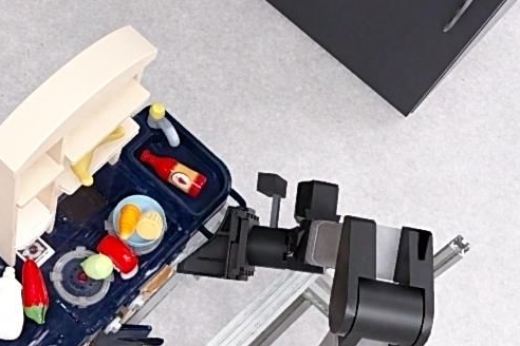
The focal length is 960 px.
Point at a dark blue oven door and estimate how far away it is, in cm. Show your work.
Position in the image: (122, 345)
Opposite edges: (94, 341), (163, 341)
Size in the image = 163 - 94 = 69 px
Physical size ≈ 10.0 cm
Depth = focal length · physical size / size in the image = 960 · 10.0 / 69 = 139.1 cm
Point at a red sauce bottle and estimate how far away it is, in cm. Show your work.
Position in the image: (170, 171)
Opposite edges: (141, 155), (201, 188)
Size in the image = √((201 - 141)² + (188 - 155)²) = 68 px
Physical size ≈ 10.0 cm
Depth = focal length · physical size / size in the image = 960 · 10.0 / 68 = 141.2 cm
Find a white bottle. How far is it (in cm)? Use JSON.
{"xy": [6, 309], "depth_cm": 122.8}
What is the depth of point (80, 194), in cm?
134.6
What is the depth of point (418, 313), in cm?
94.8
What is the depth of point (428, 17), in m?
1.804
